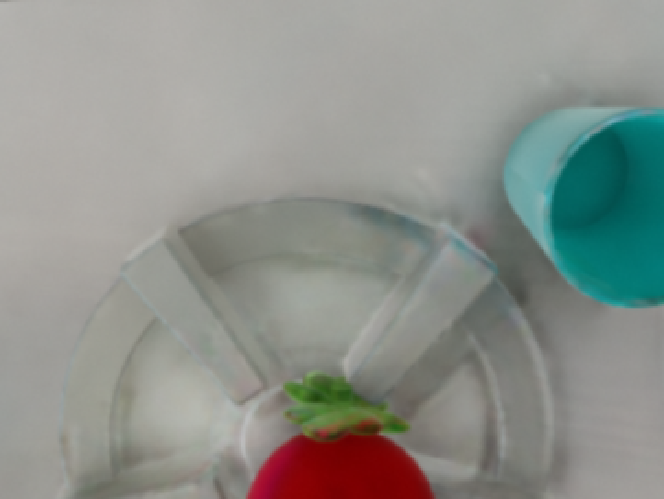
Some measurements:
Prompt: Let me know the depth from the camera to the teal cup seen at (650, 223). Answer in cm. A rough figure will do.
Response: about 24cm

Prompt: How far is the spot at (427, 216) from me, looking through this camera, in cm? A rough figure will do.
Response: about 26cm

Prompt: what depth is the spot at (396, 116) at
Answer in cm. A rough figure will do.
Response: about 25cm

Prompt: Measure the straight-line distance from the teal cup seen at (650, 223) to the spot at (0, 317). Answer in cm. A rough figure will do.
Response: about 17cm

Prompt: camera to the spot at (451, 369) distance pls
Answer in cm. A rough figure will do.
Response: about 27cm

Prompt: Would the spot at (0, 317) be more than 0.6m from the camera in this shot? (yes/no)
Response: no

